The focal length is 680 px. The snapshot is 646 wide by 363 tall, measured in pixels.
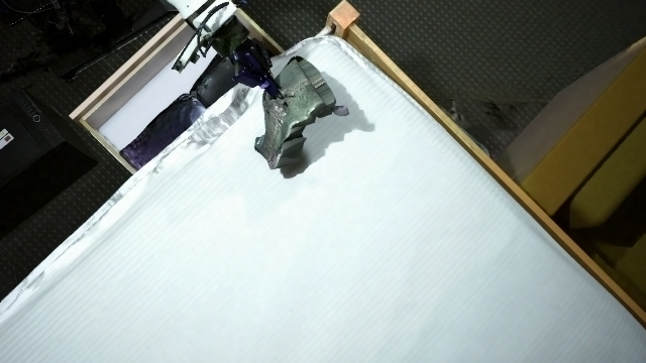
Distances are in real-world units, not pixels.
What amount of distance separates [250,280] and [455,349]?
0.49m

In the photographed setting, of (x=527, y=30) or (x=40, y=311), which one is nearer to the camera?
(x=40, y=311)

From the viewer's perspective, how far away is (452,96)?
2.87 metres

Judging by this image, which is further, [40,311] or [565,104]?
[565,104]

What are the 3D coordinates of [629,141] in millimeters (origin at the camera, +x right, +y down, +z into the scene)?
(902, -117, 1995)

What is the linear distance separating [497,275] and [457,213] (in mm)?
169

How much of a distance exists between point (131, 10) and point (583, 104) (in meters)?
1.82

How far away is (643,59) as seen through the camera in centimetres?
200.6

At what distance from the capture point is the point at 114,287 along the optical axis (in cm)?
148.9

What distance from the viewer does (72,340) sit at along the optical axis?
1466mm

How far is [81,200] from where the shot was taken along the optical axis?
105.79 inches

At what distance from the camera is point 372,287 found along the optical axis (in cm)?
153.3

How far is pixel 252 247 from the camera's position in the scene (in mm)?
1522

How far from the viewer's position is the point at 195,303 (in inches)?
58.85

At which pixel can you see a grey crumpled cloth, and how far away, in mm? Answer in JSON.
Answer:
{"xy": [290, 122], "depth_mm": 1394}

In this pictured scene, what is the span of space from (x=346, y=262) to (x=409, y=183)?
236mm

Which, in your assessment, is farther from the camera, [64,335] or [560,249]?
[560,249]

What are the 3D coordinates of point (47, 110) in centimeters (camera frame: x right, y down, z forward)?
(-99.8, -25.8, 245.8)
